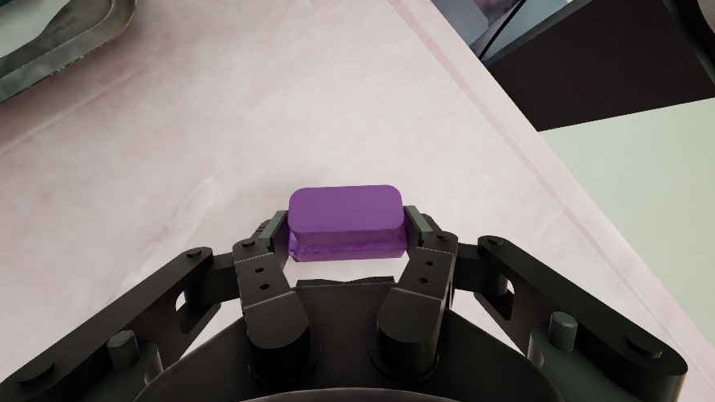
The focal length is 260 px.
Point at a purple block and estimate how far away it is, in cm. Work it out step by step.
Location: (355, 224)
Opposite edges: (288, 225), (403, 220)
Size in the image = √((403 − 288)² + (225 − 220)²) = 115 px
Real size ≈ 5.4 cm
Depth = focal length × real size / size in the image = 260 × 5.4 / 115 = 12.2 cm
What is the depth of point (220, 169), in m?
0.184
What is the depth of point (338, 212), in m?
0.128
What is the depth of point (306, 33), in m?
0.192
